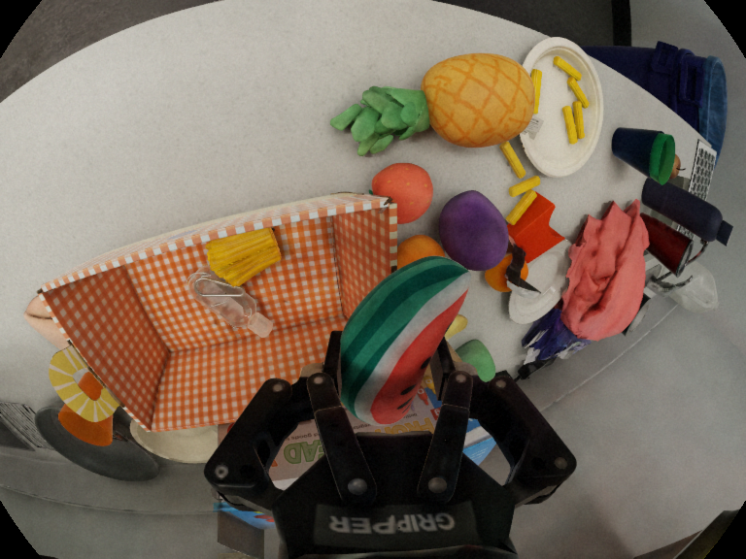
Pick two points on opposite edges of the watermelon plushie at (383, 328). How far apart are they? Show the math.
True span ≈ 4.6 cm
Endpoints: (352, 313), (434, 354)
Span in the image = sqrt((434 - 352)^2 + (354 - 313)^2) = 92 px
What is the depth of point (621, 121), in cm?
31.8
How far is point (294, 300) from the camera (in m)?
0.295
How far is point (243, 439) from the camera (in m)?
0.095
